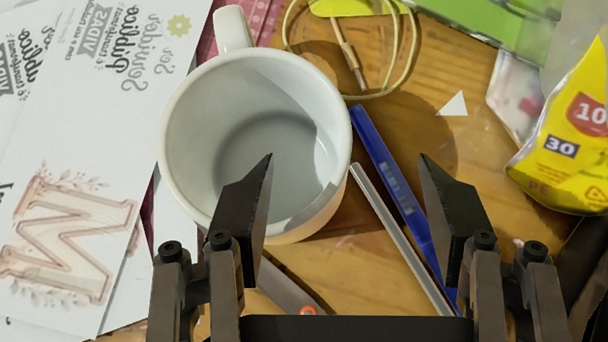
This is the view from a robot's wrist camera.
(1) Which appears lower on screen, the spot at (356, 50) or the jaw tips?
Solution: The jaw tips
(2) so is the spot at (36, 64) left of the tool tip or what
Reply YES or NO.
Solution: YES
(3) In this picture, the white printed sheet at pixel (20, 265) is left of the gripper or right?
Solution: Left
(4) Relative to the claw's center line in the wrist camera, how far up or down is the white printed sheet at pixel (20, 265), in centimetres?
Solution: 9.5 cm down
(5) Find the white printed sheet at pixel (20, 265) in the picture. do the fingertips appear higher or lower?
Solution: Higher
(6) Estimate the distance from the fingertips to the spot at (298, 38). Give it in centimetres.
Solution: About 14.7 cm
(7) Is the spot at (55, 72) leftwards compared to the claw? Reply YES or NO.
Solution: YES
